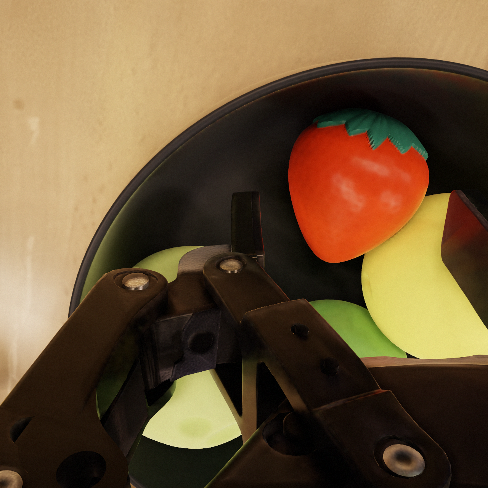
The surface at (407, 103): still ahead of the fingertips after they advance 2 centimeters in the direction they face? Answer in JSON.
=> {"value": true}
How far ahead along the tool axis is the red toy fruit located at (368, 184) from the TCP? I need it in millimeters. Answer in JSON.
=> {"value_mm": 7}
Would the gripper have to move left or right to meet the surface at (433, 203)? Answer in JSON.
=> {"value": "right"}
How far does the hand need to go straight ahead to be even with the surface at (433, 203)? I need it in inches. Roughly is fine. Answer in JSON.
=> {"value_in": 1}
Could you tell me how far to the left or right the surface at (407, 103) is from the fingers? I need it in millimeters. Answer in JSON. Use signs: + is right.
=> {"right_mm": 25}
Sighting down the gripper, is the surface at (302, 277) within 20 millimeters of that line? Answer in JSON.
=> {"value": false}
